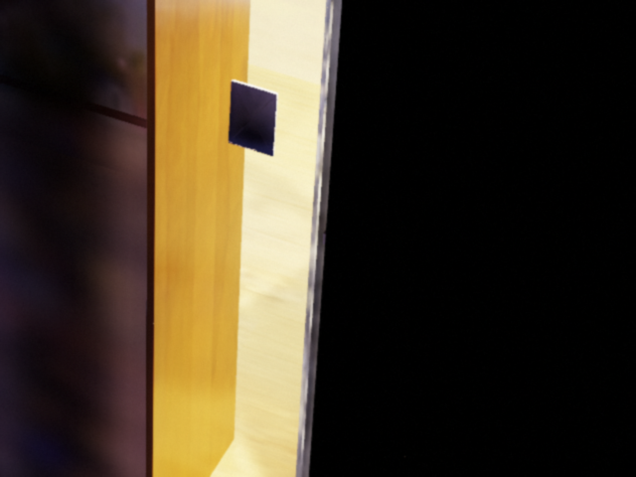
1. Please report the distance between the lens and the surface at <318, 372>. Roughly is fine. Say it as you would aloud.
four hundred five centimetres
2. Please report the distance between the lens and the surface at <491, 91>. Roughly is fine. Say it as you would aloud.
three hundred fifty-four centimetres
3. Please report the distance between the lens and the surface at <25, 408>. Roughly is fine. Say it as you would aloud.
four hundred fifty-four centimetres
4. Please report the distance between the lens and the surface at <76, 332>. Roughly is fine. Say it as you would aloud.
four hundred thirty-five centimetres
